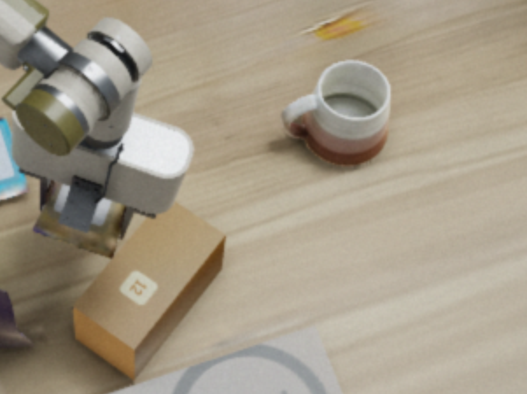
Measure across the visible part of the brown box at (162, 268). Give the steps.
Actual size ≈ 16.6 cm
Opposite edges: (96, 352), (201, 219)
Apparent size = sqrt((201 - 96)^2 + (352 - 219)^2) = 169 px
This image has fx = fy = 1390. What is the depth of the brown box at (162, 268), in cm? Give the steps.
Distance = focal length * actual size / apparent size = 1390 * 16.6 / 169 = 136.5 cm
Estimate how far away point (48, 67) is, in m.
1.000
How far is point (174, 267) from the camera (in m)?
1.331
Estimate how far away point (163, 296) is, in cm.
131.5
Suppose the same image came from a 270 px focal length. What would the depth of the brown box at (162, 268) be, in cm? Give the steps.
Distance = focal length * actual size / apparent size = 270 * 16.6 / 169 = 26.5 cm
